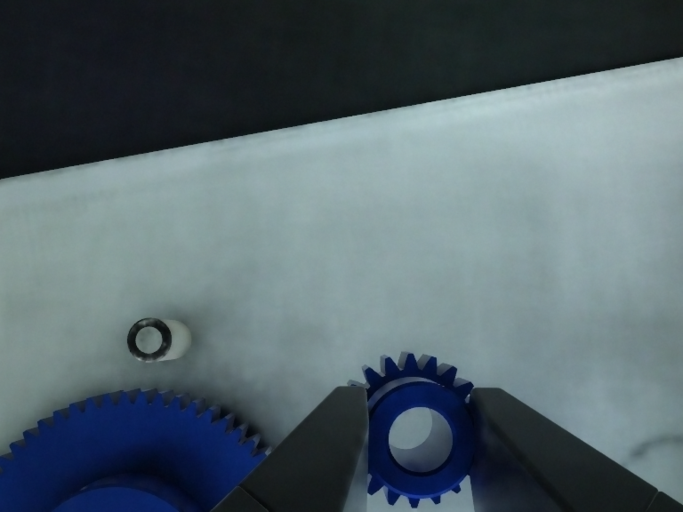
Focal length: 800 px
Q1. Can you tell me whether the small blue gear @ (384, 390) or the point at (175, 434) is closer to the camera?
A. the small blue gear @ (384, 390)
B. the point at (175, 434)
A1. A

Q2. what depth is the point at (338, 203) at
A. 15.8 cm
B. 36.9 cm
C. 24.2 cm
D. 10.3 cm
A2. A

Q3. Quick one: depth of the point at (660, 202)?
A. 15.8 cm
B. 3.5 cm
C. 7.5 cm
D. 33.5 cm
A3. A

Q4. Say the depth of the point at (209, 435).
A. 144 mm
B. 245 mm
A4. A

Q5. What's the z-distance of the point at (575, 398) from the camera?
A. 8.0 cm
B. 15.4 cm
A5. B

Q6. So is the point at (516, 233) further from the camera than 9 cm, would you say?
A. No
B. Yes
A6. B

